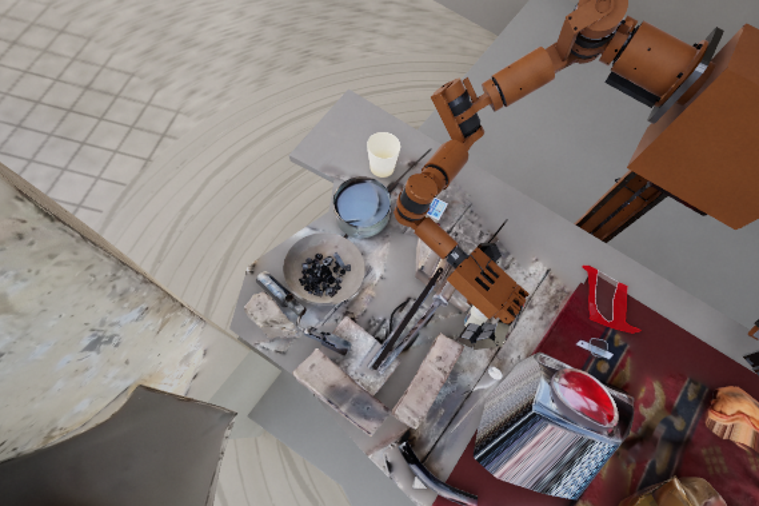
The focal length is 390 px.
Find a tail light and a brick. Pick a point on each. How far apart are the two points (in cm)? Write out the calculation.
Tail light: pixel (558, 417), depth: about 84.2 cm
Brick: pixel (443, 347), depth: about 92.5 cm
Offset across the image: about 27.5 cm
Depth offset = 92.5 - 84.2 = 8.3 cm
Total distance = sqrt(offset across the image^2 + depth offset^2) = sqrt(27.5^2 + 8.3^2) = 28.7 cm
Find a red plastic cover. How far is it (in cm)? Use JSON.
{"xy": [603, 306], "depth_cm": 112.4}
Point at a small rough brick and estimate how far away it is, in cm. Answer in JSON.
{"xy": [276, 325], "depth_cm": 89.3}
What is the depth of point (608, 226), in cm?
154.5
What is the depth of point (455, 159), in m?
0.895
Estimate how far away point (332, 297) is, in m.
1.034
